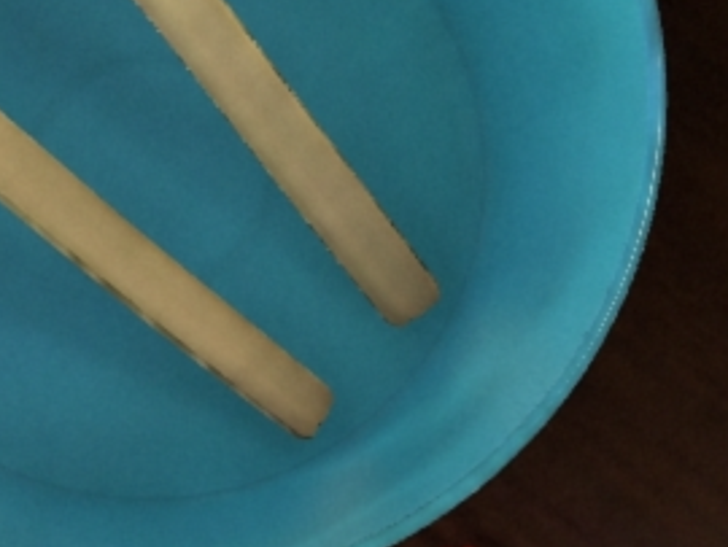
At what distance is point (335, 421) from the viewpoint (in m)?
1.030

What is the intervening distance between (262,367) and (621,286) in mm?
80

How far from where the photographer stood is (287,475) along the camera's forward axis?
1.022 meters

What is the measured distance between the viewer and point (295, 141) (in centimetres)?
101.8

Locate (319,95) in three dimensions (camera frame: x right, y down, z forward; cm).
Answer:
(-0.8, -3.2, 104.3)

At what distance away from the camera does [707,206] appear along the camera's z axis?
1044 millimetres

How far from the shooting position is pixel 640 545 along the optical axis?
40.57 inches

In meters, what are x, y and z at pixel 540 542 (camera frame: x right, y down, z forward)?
(0.031, 0.048, 1.030)

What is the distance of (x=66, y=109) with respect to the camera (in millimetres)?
1042

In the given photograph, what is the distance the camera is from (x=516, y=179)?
3.362 feet

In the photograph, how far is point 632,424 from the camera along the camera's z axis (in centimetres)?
103.5

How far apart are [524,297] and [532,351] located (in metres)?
0.019

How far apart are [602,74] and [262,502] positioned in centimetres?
9.5

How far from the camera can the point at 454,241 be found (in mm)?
1037

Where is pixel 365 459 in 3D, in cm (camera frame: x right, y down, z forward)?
(0.0, 3.2, 100.7)
